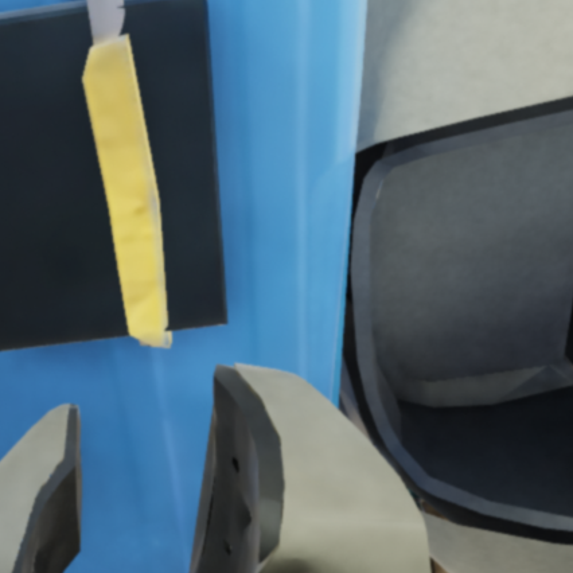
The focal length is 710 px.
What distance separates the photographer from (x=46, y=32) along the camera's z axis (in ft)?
0.373

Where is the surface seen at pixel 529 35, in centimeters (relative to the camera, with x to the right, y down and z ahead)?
(9.0, -9.6, 31.2)

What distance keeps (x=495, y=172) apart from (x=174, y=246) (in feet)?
1.176

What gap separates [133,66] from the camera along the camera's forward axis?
4.65 inches

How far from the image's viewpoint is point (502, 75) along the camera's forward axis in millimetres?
321

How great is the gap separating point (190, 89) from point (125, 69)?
11mm

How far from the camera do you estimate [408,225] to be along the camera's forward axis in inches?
18.62

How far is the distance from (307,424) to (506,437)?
46.9 cm

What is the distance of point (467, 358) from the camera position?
541mm

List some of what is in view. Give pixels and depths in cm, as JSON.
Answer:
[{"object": "yellow utility knife", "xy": [127, 171], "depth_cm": 12.7}]

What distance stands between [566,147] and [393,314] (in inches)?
5.51

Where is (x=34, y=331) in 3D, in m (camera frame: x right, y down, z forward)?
(-0.053, 0.009, 0.143)

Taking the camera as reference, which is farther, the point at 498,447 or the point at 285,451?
the point at 498,447

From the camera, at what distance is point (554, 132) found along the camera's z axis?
17.87 inches

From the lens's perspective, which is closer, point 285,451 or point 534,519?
point 285,451

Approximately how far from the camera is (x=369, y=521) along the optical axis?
8.1cm

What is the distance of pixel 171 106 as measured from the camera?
12.3 cm
